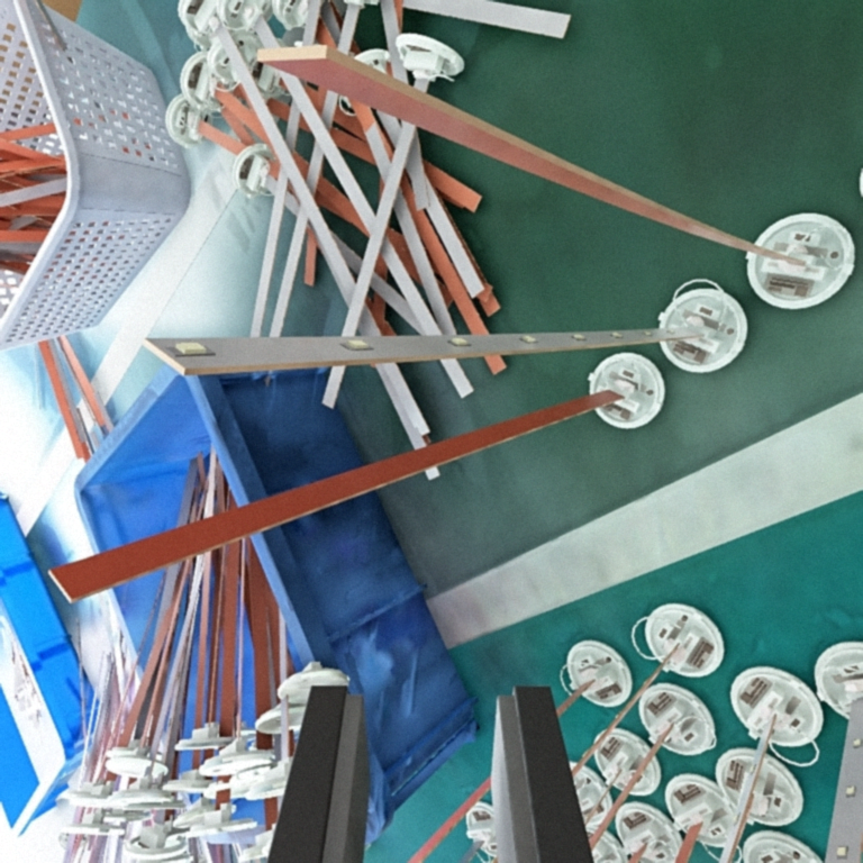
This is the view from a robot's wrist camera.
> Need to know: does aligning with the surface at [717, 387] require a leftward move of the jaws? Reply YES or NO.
NO.
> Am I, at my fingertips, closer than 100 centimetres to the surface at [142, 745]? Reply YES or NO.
YES.
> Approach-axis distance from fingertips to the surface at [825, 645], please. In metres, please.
0.138
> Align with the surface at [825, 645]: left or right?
right
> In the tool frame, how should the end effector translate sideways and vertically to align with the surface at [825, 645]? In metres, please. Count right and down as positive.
[0.195, 0.128]
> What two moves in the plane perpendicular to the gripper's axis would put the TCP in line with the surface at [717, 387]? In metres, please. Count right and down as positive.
[0.147, 0.021]
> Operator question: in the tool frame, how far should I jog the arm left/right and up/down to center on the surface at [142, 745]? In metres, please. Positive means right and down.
[-0.212, 0.307]
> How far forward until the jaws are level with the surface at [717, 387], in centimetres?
21.0
